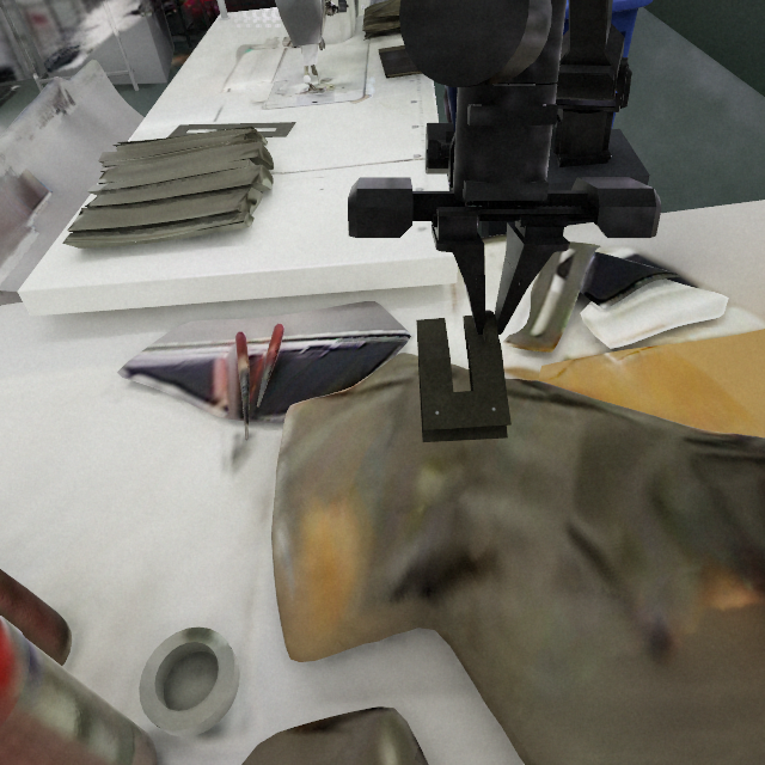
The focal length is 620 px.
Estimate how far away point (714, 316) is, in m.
0.62
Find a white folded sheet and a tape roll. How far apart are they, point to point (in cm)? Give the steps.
White folded sheet: pixel (609, 326), depth ≈ 62.1 cm
Tape roll: pixel (193, 696), depth ≈ 42.3 cm
Offset across the image ≈ 44.9 cm
Depth offset = 62.1 − 42.3 = 19.8 cm
Straight-line distance = √(offset across the image² + depth offset²) = √(44.9² + 19.8²) = 49.1 cm
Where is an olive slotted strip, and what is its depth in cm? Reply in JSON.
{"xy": [436, 401], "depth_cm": 39.9}
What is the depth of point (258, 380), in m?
0.63
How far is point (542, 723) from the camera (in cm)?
33.5
